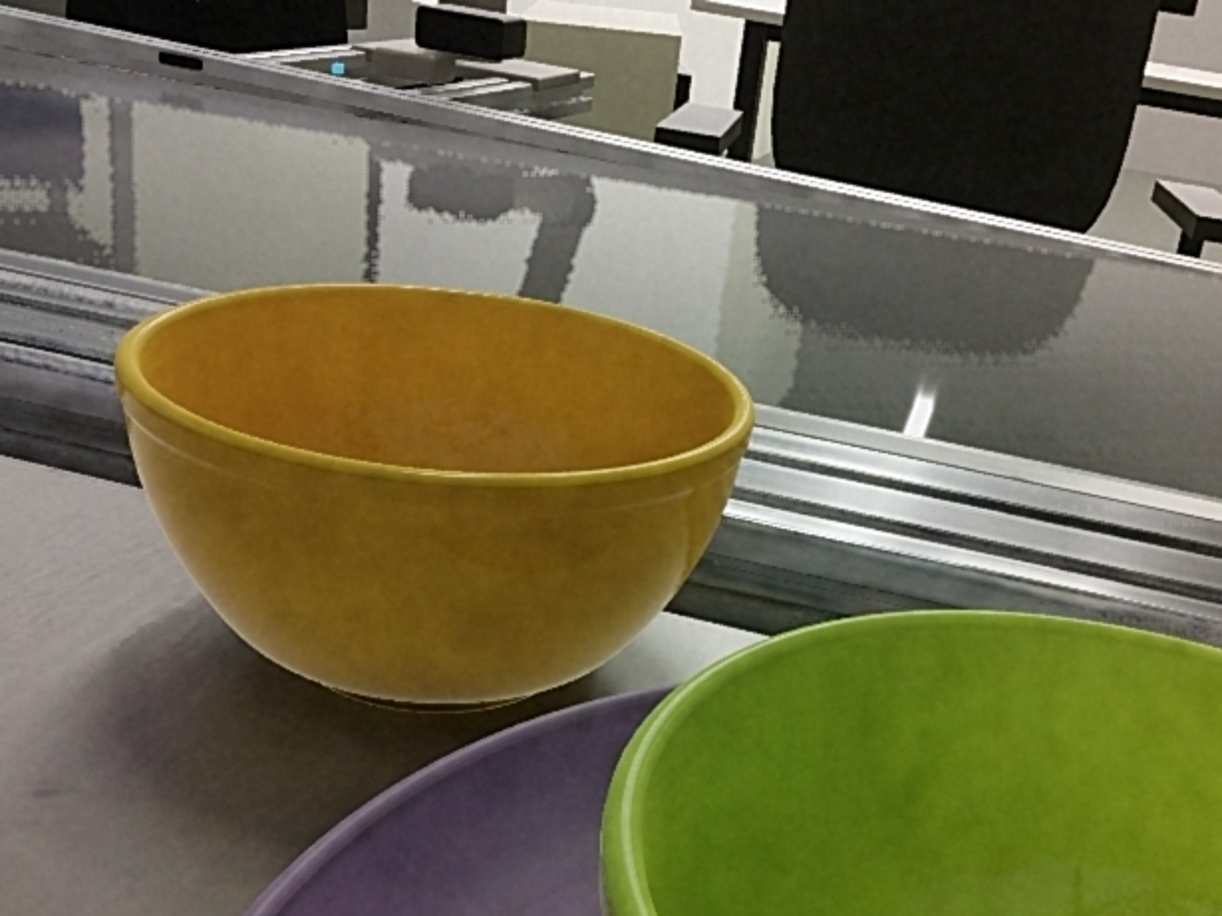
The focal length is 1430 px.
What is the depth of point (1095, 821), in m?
0.19
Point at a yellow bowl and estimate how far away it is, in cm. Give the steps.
Position in the image: (517, 535)
Endpoints: (137, 467), (715, 531)
Apparent size = √((715 − 137)² + (531 − 467)²) = 582 px
Real size ≈ 9.4 cm
Distance = focal length × real size ÷ apparent size = 1430 × 9.4 ÷ 582 = 23.1 cm
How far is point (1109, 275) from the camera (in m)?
0.77
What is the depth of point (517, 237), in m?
0.64
